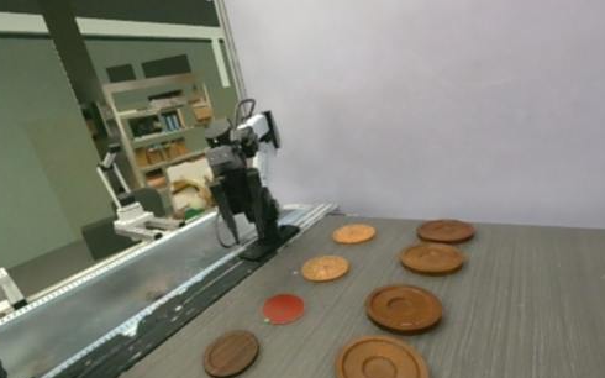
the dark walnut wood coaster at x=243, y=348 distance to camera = 16.6 inches
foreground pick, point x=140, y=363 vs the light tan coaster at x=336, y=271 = point x=140, y=363
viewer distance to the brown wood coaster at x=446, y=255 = 23.2 inches
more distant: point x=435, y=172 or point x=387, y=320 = point x=435, y=172
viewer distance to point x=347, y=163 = 37.3 inches
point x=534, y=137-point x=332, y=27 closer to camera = point x=534, y=137
